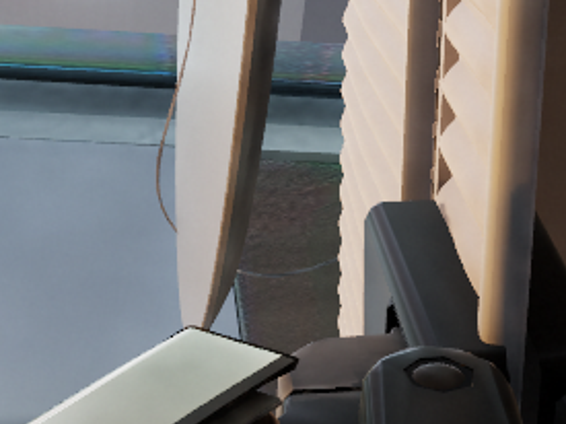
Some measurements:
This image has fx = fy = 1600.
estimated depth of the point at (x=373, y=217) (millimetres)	166
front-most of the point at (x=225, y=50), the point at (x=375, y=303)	point at (x=375, y=303)
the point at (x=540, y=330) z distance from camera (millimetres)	142
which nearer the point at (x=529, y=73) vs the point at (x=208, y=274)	point at (x=529, y=73)
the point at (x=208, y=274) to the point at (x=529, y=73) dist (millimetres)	912
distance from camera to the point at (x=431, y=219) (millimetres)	163
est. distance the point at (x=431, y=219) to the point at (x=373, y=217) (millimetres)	6
